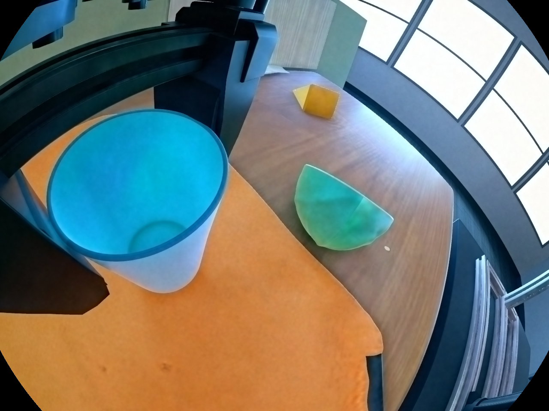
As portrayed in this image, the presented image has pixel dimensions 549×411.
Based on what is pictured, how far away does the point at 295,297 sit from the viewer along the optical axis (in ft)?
0.321

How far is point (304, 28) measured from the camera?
0.864 feet

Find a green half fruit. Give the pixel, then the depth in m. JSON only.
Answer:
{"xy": [360, 223], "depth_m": 0.088}

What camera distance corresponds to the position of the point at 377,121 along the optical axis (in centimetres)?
29.9

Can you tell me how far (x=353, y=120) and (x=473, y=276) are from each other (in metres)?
0.298

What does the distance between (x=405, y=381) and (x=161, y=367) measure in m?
0.135

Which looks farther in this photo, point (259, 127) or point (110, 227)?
point (259, 127)

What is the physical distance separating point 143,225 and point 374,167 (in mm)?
207

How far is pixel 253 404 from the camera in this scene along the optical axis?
6.2 cm

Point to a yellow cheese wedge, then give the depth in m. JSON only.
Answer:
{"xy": [316, 99], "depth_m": 0.212}

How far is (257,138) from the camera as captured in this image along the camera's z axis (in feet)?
0.543

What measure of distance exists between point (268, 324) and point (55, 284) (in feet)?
0.279

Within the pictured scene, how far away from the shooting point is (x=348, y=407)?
6.6 cm

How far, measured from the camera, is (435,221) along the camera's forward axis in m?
0.190

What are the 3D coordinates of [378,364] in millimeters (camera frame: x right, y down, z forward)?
(52, 80, 77)

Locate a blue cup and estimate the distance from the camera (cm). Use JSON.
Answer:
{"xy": [141, 227], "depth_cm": 7.7}

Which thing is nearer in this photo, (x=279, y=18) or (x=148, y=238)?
(x=148, y=238)

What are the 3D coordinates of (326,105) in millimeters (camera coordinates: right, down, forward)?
(59, -113, 220)

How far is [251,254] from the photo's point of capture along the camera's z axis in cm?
10.5

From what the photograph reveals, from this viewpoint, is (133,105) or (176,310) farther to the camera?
(133,105)
